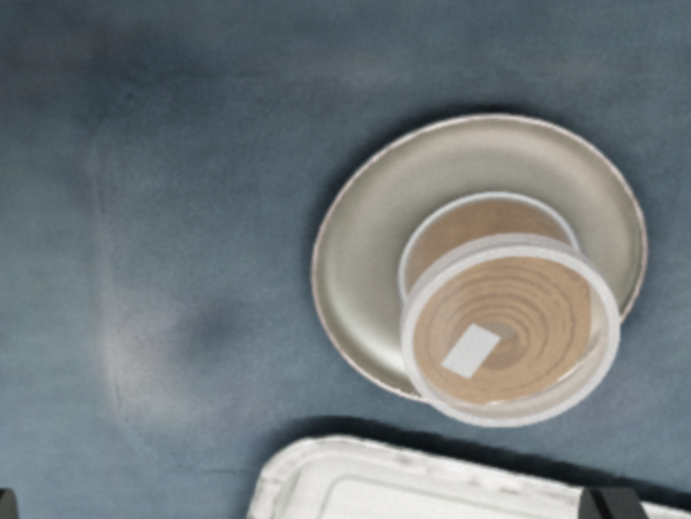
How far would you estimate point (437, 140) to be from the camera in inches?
14.88

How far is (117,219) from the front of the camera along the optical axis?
0.395m

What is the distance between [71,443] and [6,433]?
0.099ft

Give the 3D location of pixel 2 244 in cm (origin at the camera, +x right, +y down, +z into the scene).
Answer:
(-14.3, -0.6, 40.0)

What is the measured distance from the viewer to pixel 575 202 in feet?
1.296

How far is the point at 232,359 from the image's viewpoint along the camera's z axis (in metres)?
0.431

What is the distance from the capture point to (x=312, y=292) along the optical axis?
397 millimetres

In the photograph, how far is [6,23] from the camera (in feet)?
1.163

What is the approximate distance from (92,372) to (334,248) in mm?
127

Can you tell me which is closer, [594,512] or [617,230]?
[594,512]

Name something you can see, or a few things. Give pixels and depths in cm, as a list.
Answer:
- round container [496,288]: 35.3 cm

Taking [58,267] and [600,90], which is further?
[58,267]

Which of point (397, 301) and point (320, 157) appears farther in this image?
point (397, 301)

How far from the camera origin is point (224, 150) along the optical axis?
382mm

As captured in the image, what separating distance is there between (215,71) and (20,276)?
126 mm

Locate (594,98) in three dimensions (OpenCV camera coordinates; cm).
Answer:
(9.6, -6.2, 37.5)

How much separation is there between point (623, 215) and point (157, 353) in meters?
0.208

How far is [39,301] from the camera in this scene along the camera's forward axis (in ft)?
1.358
